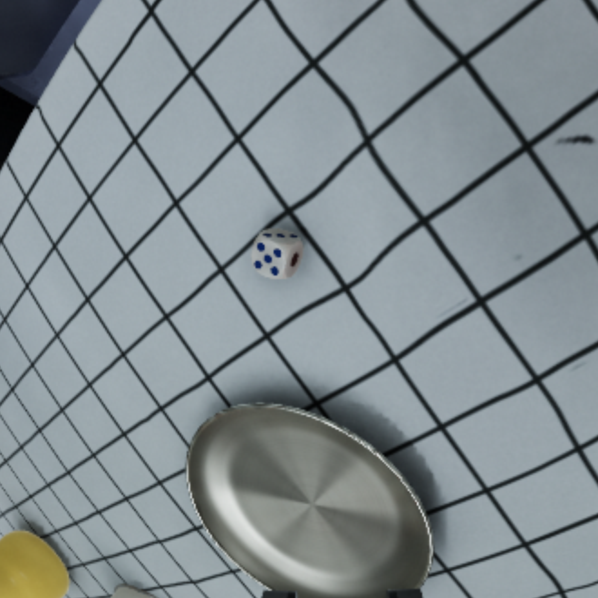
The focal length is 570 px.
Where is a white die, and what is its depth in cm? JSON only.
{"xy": [281, 252], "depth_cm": 22.2}
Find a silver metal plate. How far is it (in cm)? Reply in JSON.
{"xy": [321, 546], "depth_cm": 28.0}
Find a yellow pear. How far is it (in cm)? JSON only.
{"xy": [26, 584], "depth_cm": 38.9}
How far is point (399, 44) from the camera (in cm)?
19.2
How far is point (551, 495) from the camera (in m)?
0.218
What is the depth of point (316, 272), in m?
0.236
